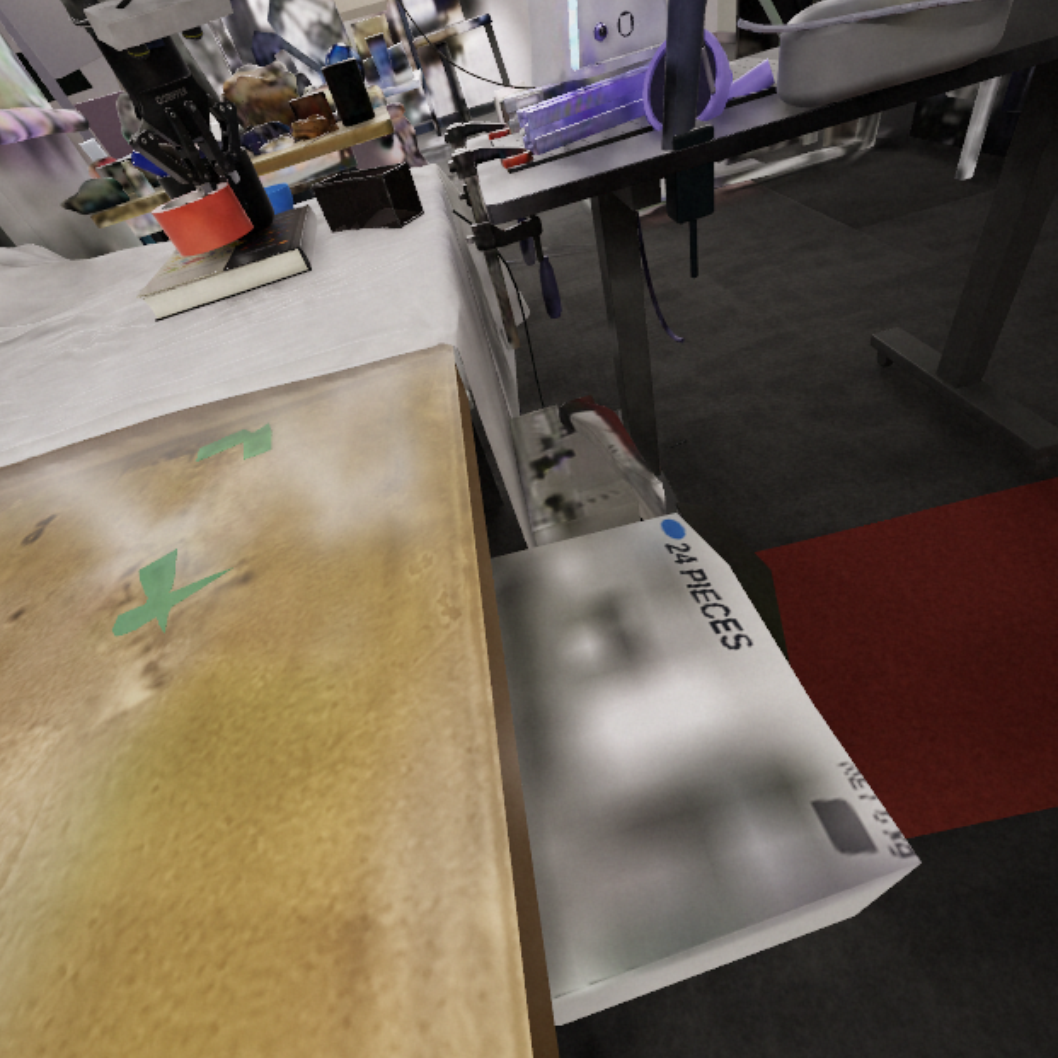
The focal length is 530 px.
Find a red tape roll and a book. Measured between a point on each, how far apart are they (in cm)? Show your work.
Red tape roll: pixel (207, 227), depth ≈ 65.4 cm
Book: pixel (232, 273), depth ≈ 68.0 cm
Gap across the image ≈ 4.3 cm
Depth gap = 68.0 - 65.4 = 2.6 cm
Total distance = √(gap across the image² + depth gap²) = √(4.3² + 2.6²) = 5.0 cm
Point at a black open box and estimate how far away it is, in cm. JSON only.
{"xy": [396, 189], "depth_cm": 72.9}
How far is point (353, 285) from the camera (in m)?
0.61
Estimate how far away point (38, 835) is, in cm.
21.4
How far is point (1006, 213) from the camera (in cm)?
101.9
